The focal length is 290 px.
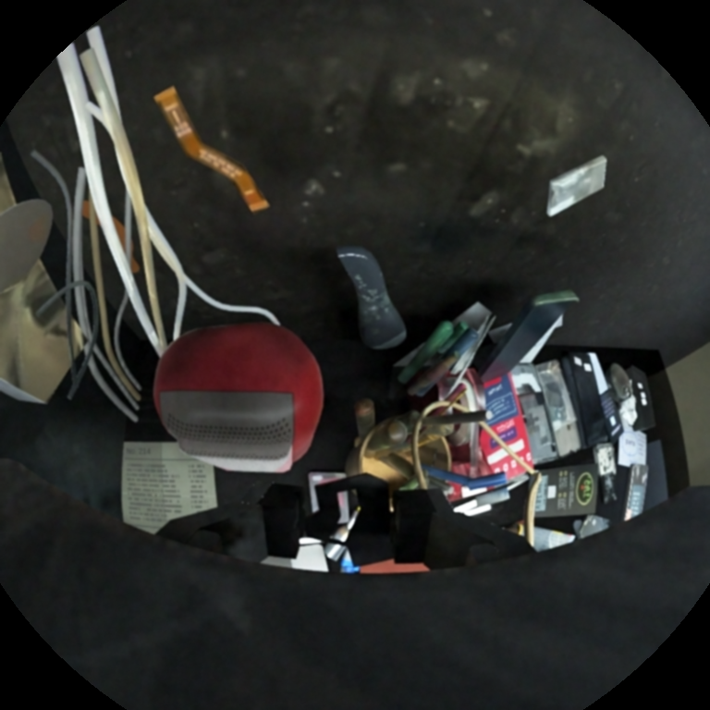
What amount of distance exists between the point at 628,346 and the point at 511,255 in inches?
25.94

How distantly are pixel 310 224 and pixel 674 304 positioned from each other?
0.748 meters

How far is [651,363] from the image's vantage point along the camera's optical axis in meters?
0.572

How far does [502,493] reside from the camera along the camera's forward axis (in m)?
0.174

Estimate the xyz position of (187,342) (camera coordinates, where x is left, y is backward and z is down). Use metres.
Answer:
(0.118, -0.181, -0.009)

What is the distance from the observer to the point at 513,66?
9.3cm

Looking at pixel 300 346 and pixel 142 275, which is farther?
pixel 142 275

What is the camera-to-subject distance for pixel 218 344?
0.183m

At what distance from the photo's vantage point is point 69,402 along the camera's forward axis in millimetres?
184

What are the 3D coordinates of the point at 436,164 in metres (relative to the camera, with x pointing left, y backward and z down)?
(-0.058, -0.170, -0.135)

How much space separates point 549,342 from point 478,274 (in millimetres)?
312

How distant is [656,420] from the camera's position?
48.0 cm

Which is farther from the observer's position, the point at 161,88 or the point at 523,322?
the point at 523,322

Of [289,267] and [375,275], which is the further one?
[289,267]

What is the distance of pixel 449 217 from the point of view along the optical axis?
21.7 centimetres

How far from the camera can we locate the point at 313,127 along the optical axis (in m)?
0.140

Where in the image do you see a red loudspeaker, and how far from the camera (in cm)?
(262, 389), 17.6 cm

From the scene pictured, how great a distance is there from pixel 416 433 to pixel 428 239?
0.543ft
